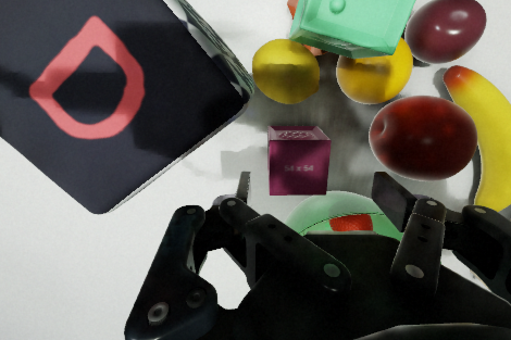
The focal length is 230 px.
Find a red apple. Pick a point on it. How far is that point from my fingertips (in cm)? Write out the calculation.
Where the fingertips would meet: pixel (308, 176), depth ≈ 17.1 cm
Red apple: pixel (419, 125), depth ≈ 17.5 cm
Ahead = object depth − fingertip depth = 17.5 − 17.1 = 0.4 cm
Right of the fingertips ≈ 8.7 cm
Down from the fingertips ≈ -3.8 cm
Distance = √(ahead² + right² + down²) = √(0.4² + 8.7² + (-3.8)²) = 9.5 cm
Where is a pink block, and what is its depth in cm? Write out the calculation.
Location: (310, 156)
Opposite edges: (267, 160), (329, 160)
Size in pixels = 329 − 267 = 62 px
True size ≈ 5.4 cm
Depth = focal length × true size / size in pixels = 230 × 5.4 / 62 = 20.0 cm
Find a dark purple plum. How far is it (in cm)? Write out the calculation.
Location: (435, 24)
Opposite edges: (432, 0), (460, 57)
Size in pixels = √((460 − 432)² + (57 − 0)²) = 64 px
True size ≈ 5.3 cm
Depth = focal length × true size / size in pixels = 230 × 5.3 / 64 = 19.0 cm
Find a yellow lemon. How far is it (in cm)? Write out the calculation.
Location: (291, 75)
Opposite edges: (252, 71), (319, 71)
Size in pixels = 319 − 252 = 67 px
True size ≈ 5.5 cm
Depth = focal length × true size / size in pixels = 230 × 5.5 / 67 = 18.9 cm
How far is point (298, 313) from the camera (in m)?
0.063
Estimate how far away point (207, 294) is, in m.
0.066
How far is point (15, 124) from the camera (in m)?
0.079
